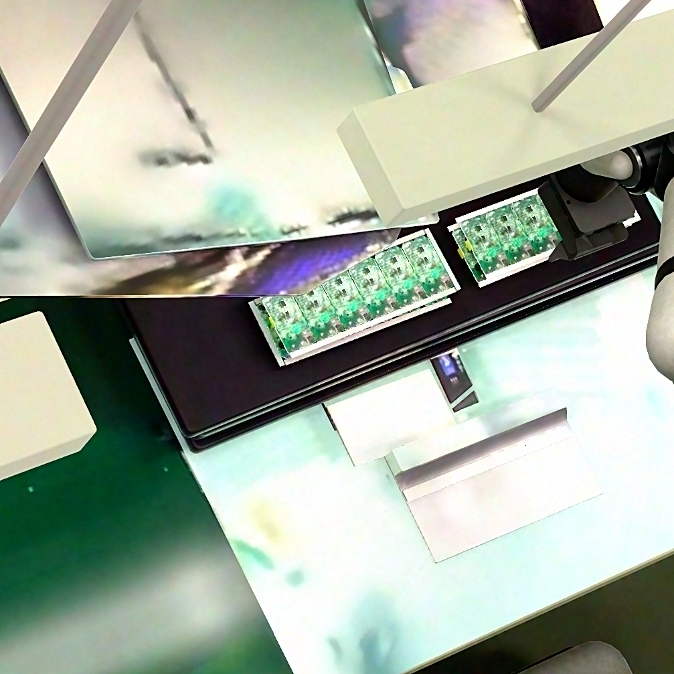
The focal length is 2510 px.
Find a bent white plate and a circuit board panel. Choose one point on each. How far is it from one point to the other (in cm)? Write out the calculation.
Bent white plate: pixel (415, 429), depth: about 227.4 cm
Circuit board panel: pixel (538, 238), depth: about 230.8 cm
Gap across the image: about 20.7 cm
Depth gap = 230.8 - 227.4 = 3.4 cm
Distance = sqrt(gap across the image^2 + depth gap^2) = sqrt(20.7^2 + 3.4^2) = 21.0 cm
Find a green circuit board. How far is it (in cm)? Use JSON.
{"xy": [278, 308], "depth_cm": 216.7}
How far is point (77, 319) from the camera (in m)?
2.186
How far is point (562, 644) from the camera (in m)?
3.113
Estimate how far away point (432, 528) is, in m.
2.240
